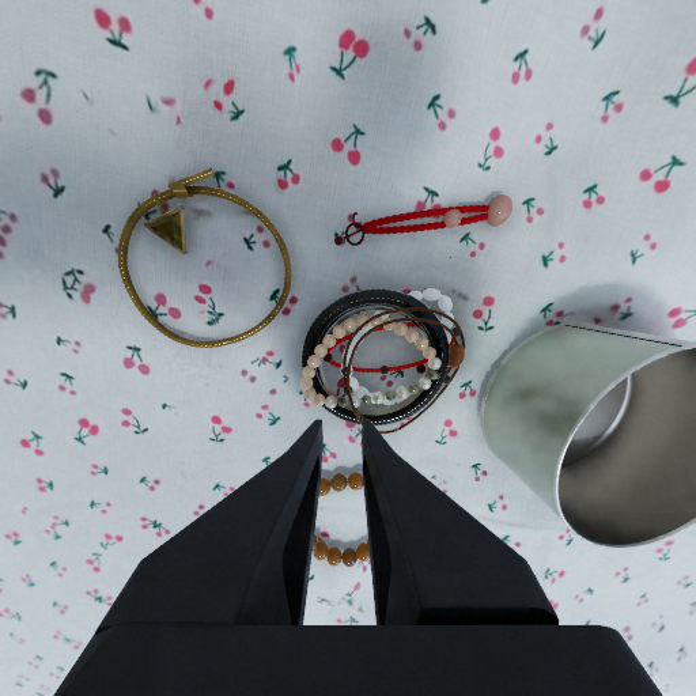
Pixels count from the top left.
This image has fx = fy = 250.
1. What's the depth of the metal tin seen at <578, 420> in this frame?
98 millimetres
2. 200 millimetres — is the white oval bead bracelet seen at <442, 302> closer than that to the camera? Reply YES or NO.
YES
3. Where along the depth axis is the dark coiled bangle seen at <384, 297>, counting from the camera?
123 millimetres
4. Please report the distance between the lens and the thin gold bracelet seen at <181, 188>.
106 millimetres
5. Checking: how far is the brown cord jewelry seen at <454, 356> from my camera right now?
141 millimetres
